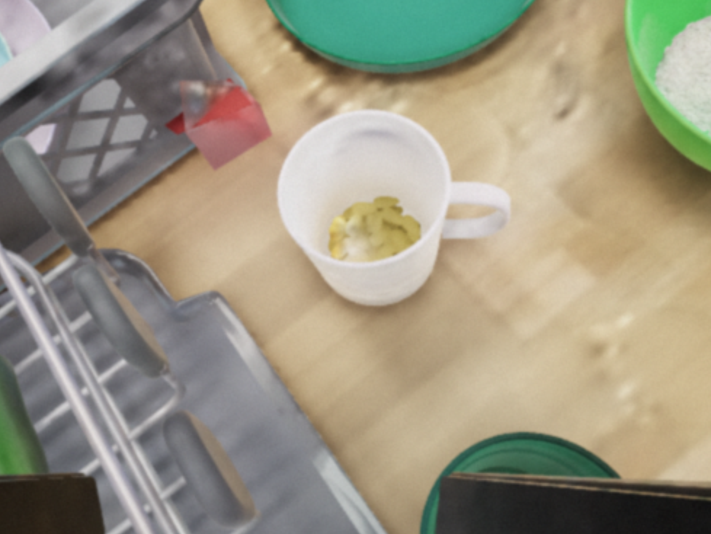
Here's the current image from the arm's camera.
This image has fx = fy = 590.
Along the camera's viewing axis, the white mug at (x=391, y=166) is 0.293 m out.
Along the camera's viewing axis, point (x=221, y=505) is 0.160 m out.
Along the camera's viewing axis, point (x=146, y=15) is 0.270 m out.
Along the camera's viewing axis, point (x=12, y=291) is 0.205 m out.
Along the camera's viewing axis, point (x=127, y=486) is 0.180 m out.
